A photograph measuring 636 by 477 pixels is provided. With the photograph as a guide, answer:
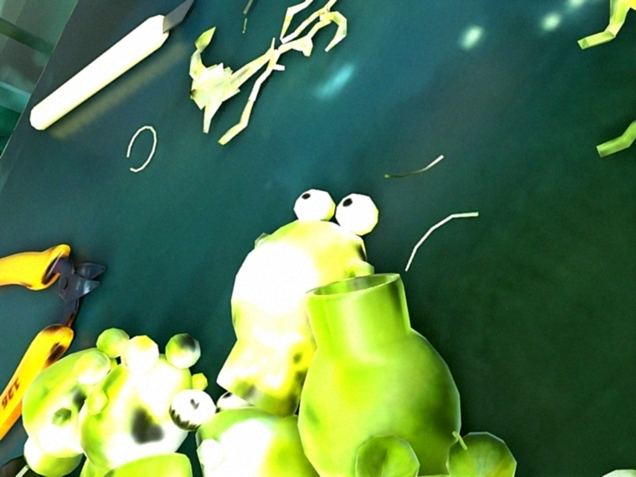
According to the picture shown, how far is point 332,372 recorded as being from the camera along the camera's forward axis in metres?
0.11

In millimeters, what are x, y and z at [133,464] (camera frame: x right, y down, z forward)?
(-40, 50, 121)

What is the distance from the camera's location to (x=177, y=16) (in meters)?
0.23

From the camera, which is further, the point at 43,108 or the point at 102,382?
the point at 43,108

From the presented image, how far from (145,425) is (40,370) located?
0.346 ft

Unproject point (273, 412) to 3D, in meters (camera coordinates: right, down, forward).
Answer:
(-0.010, 0.040, 0.127)

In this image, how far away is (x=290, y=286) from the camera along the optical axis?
125 mm

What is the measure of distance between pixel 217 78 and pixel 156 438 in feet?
0.39

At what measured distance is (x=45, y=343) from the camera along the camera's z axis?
0.23 meters

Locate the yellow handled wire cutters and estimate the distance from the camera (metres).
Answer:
(45, 347), 0.232 metres

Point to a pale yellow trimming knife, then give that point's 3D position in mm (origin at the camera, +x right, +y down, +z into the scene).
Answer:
(144, 42), at (-75, -85, 239)

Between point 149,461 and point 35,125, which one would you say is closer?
point 149,461

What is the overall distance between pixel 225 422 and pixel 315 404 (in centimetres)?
3.1

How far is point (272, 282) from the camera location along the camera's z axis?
0.13 metres

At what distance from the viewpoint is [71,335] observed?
0.23 metres

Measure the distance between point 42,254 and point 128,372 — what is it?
0.13 m

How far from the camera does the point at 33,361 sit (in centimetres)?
23.6

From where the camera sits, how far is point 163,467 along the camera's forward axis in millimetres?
122

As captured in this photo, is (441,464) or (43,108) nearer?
(441,464)
